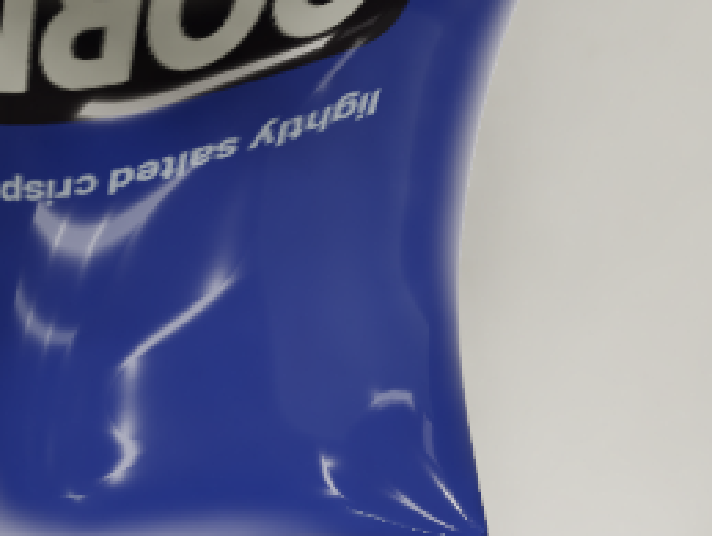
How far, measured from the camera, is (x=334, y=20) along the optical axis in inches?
7.66

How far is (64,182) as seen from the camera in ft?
0.648

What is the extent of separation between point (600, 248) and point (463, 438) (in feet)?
0.191

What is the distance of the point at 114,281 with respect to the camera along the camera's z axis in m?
0.208

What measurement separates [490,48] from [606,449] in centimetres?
12.4

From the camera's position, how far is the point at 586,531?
12.93 inches

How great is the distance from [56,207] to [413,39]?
0.050m

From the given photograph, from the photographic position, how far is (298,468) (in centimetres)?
25.4

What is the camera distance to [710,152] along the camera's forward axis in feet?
1.013

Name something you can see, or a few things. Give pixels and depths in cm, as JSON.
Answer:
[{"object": "blue snack bag", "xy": [232, 235], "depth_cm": 21.1}]

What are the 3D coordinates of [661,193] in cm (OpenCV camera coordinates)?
(5.8, -1.4, 30.8)

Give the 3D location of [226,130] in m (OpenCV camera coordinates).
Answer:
(-0.016, -0.017, 0.198)

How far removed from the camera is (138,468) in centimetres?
23.7

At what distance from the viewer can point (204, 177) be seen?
0.202 meters
